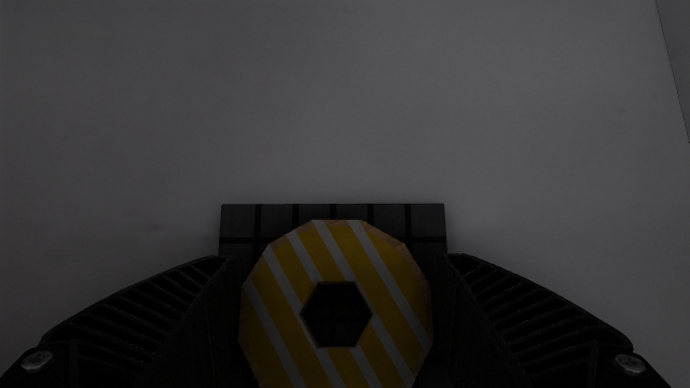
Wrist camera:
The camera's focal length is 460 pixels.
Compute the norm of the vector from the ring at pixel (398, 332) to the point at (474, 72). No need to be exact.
0.10 metres
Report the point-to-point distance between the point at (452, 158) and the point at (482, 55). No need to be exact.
0.04 metres
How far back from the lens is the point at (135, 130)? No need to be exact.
0.16 metres
